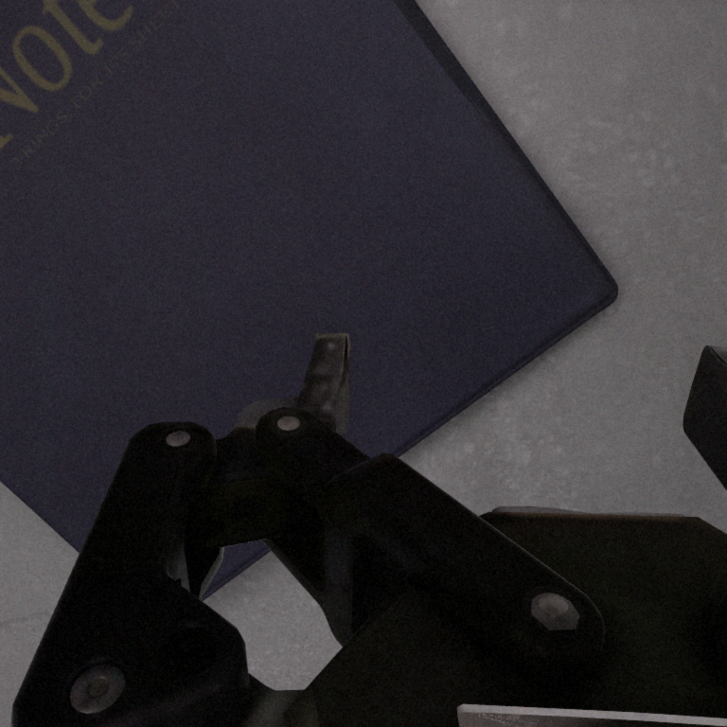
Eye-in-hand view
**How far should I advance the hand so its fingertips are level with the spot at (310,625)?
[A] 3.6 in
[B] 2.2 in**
[A] 3.6 in

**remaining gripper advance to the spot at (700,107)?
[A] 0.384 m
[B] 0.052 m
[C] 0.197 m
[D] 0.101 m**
[D] 0.101 m

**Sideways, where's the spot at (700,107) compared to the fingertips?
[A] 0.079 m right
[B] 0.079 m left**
[A] 0.079 m right

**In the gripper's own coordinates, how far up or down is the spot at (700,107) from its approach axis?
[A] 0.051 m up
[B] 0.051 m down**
[A] 0.051 m up

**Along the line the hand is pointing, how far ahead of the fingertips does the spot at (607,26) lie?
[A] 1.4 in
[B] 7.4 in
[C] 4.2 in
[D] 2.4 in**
[C] 4.2 in

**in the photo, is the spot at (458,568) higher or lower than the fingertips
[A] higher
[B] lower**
[B] lower

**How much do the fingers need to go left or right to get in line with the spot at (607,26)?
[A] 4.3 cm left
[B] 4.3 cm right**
[B] 4.3 cm right

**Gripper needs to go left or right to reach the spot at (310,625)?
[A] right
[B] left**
[B] left

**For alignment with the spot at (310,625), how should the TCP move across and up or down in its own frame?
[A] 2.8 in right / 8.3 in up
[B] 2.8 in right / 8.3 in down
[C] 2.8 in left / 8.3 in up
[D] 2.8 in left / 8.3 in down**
[D] 2.8 in left / 8.3 in down

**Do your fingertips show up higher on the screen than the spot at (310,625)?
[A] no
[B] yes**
[B] yes

